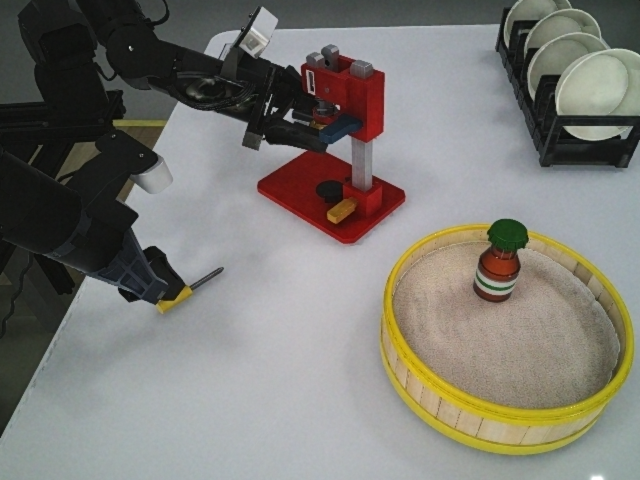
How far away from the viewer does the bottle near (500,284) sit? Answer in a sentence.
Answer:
The distance between the lens and the bottle near (500,284) is 469 millimeters.
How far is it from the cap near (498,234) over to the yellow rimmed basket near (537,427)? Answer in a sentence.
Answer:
Going straight from the cap near (498,234) to the yellow rimmed basket near (537,427) covers 160 millimeters.
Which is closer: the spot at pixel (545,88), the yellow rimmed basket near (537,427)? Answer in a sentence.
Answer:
Of the spot at pixel (545,88) and the yellow rimmed basket near (537,427), the camera is closer to the yellow rimmed basket near (537,427).
